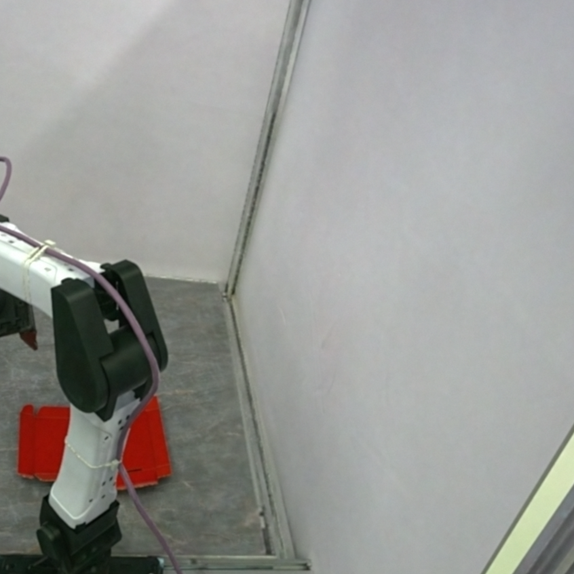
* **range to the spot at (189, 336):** 53.0 inches
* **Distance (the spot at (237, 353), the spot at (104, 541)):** 23.8 inches
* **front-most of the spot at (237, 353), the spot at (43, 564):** the spot at (43, 564)
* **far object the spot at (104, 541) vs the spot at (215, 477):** the spot at (215, 477)
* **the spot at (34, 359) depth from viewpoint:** 46.6 inches
